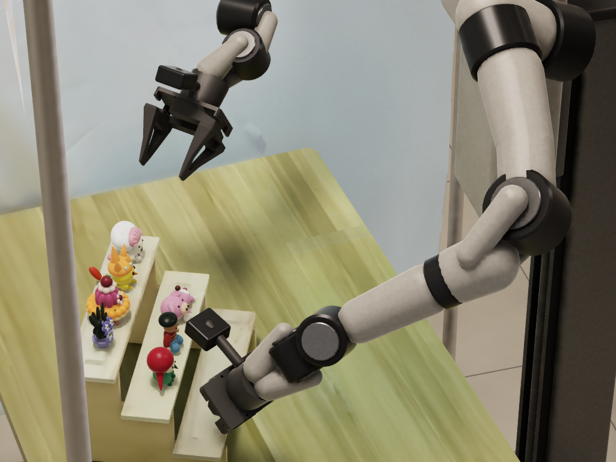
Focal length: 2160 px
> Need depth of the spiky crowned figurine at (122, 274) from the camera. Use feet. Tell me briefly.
9.2 ft.
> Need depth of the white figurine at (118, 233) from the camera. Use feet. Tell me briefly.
9.4 ft.
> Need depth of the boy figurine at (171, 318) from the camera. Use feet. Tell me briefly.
9.2 ft.
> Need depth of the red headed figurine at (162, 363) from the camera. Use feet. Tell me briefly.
9.0 ft.
